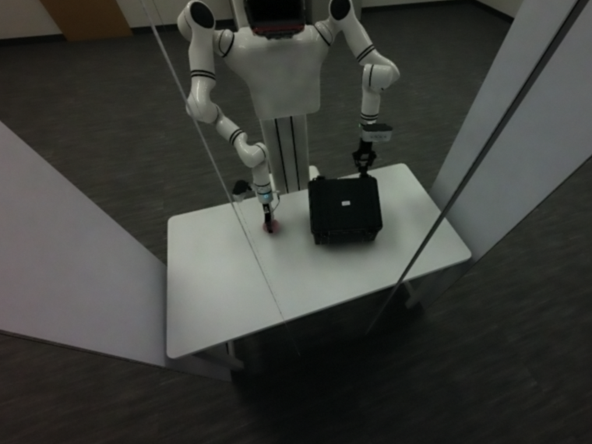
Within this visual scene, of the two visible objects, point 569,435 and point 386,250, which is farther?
point 569,435

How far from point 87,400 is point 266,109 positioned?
1.757 meters

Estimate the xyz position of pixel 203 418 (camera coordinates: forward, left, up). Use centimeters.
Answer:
(134.8, 45.4, -102.3)

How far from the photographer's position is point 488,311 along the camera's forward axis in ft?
4.789

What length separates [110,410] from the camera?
1.431 m

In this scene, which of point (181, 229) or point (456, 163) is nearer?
point (456, 163)

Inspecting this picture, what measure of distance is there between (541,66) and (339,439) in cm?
159.3

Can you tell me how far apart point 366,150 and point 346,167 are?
149.9 cm

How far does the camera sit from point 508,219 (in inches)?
30.40

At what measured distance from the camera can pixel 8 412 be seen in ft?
4.904

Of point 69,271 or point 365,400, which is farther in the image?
point 365,400

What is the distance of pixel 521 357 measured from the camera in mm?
1286

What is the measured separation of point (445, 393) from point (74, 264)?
1686 mm

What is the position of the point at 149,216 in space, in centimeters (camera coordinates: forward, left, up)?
(222.2, 113.4, 3.8)

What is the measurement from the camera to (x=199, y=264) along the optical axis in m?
1.044

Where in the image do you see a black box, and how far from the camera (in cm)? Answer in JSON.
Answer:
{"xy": [342, 199], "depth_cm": 94.7}

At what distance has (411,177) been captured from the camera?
47.92 inches

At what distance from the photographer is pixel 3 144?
0.595 m
